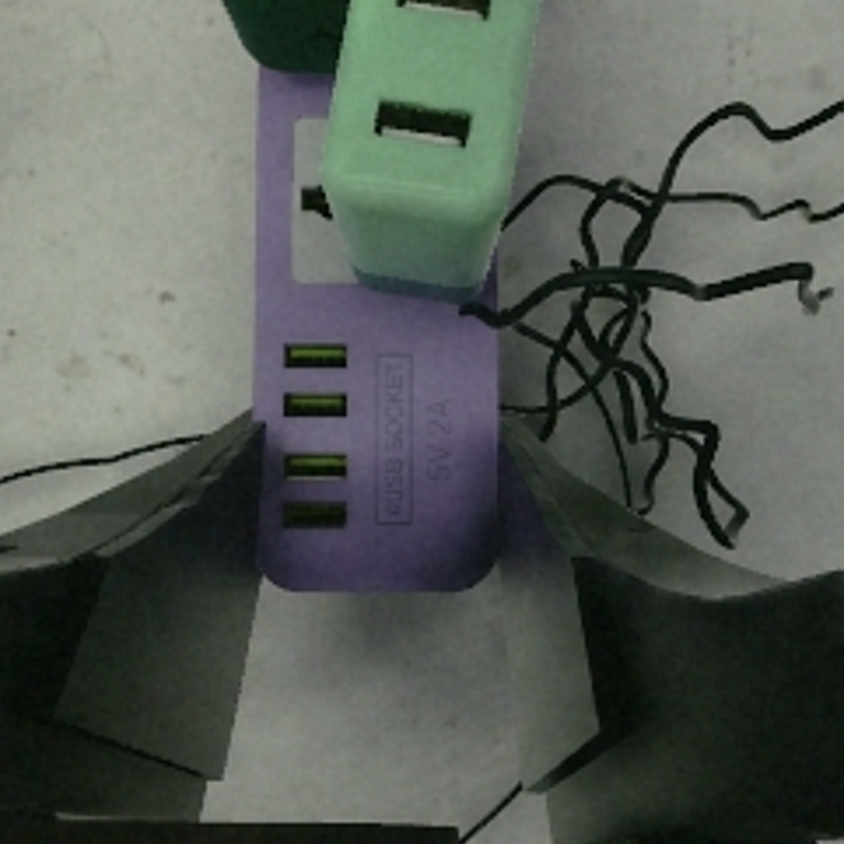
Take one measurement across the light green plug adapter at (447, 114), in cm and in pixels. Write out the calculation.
Actual size: about 2.6 cm
Opposite edges: (332, 96), (521, 127)
Size in the image = sqrt((521 - 332)^2 + (127 - 96)^2) = 192 px
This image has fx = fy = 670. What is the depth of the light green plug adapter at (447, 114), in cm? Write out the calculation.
Depth = focal length * actual size / size in the image = 670 * 2.6 / 192 = 9.1 cm
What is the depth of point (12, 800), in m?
0.061
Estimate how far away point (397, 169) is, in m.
0.088
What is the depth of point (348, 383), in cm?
13.3
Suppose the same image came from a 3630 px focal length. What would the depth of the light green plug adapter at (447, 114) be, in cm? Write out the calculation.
Depth = focal length * actual size / size in the image = 3630 * 2.6 / 192 = 49.2 cm
